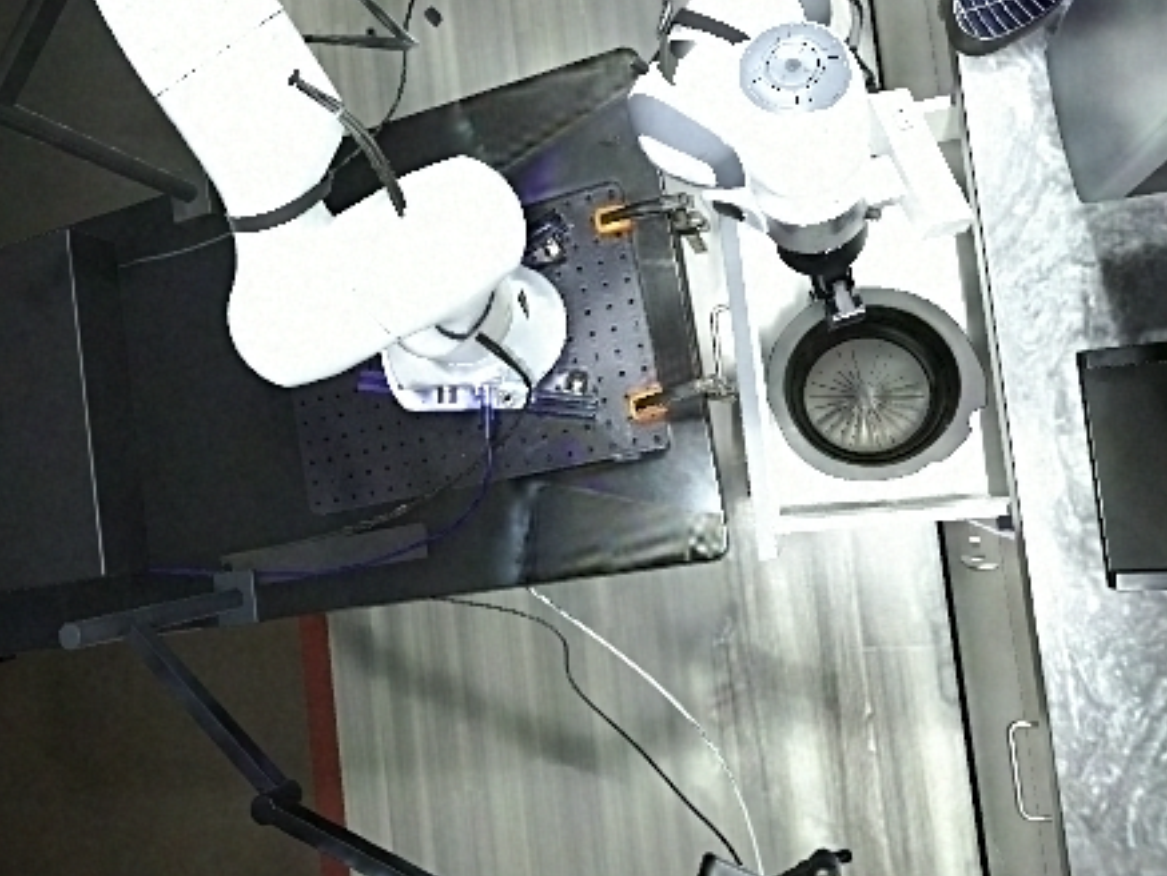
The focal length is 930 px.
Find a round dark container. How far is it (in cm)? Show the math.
Pixel: (837, 407)
Edges: (877, 285), (877, 480)
Size in the image = 480 - 285 = 195 px
Real size ≈ 18.5 cm
Depth = focal length · real size / size in the image = 930 · 18.5 / 195 = 88.2 cm
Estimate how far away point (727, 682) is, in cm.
174.2
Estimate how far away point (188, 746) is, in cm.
215.9
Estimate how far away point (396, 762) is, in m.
1.974
